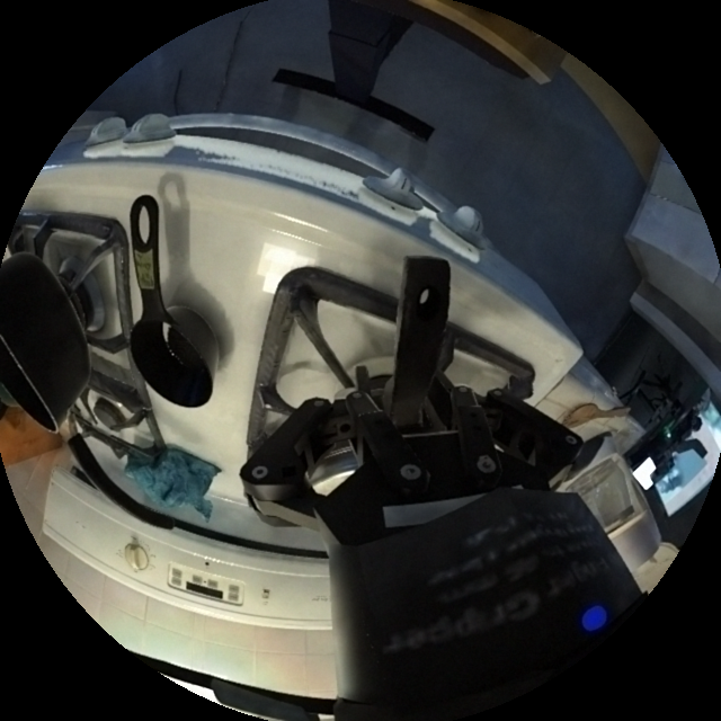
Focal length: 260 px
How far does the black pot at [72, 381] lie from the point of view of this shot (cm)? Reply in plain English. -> Depth: 12.9 cm.
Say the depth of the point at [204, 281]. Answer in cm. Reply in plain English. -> Roughly 16.0 cm from the viewpoint.
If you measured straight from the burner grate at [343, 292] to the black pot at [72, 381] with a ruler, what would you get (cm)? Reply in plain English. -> Best guess: 26.8 cm.
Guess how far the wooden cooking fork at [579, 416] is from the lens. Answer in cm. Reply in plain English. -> 28.9 cm from the camera.
